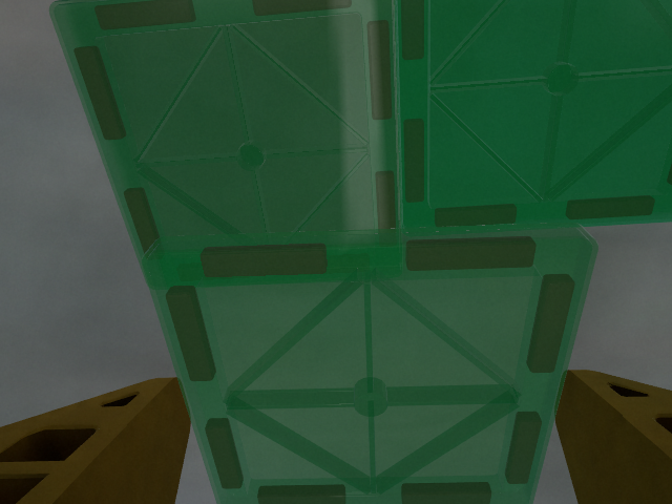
Question: How far is it from the surface at column 584, row 443 over to the green magnetic tile at column 427, row 360?
[A] 78 mm [B] 32 mm [C] 50 mm [D] 120 mm
Answer: B

Question: In three-dimensional space, how far apart are the surface at column 129, row 352 and the surface at column 89, row 285?
[A] 28 mm [B] 43 mm
Answer: A

Question: How far away from the viewer does the surface at column 56, row 396 sit?
[A] 169 mm [B] 114 mm [C] 251 mm [D] 372 mm
Answer: A

Question: Is the green magnetic tile at column 427, row 360 in excess of 40 mm from the lens?
[A] No [B] Yes
Answer: B

